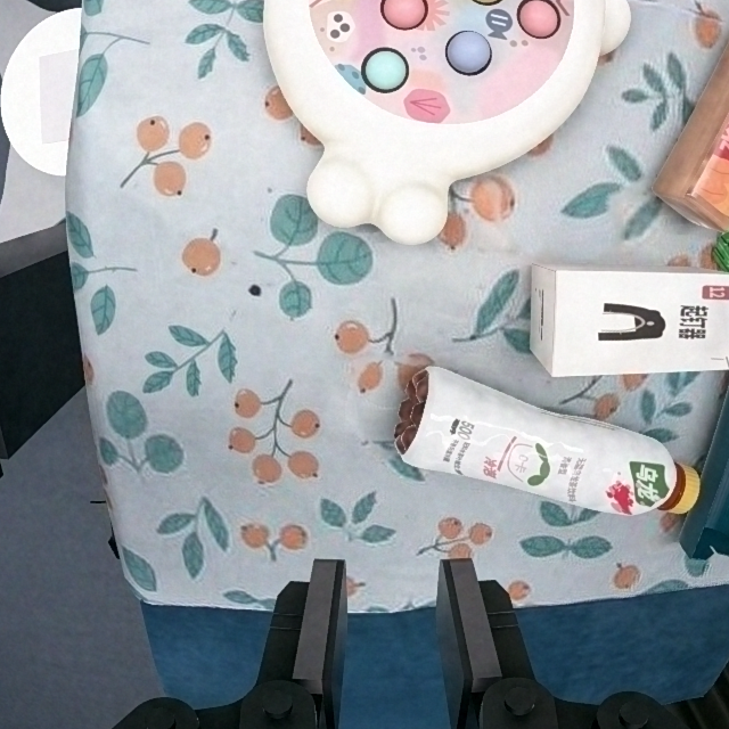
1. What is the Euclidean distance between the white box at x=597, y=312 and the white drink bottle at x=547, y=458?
94 millimetres.
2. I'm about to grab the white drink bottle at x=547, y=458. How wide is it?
52 millimetres.
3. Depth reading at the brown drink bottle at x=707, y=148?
297 millimetres.
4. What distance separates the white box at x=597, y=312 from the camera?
313 millimetres.
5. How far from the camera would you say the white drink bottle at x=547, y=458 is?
343 millimetres.
